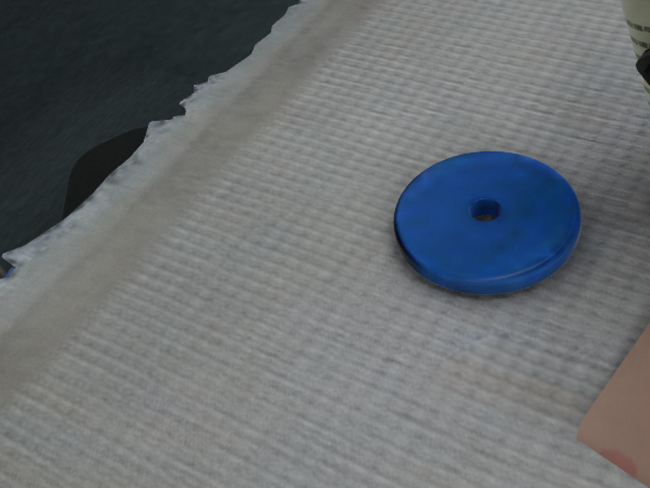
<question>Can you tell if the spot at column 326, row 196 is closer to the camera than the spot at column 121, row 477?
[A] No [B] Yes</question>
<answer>[A] No</answer>
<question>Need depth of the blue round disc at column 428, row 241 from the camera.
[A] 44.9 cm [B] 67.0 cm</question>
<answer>[A] 44.9 cm</answer>
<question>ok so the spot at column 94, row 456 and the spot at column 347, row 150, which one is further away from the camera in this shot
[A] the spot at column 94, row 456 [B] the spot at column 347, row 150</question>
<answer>[B] the spot at column 347, row 150</answer>
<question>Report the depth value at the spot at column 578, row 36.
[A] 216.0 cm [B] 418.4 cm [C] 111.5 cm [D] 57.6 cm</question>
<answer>[D] 57.6 cm</answer>
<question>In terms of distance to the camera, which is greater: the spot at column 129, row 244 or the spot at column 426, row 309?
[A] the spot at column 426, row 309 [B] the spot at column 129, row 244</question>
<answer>[B] the spot at column 129, row 244</answer>
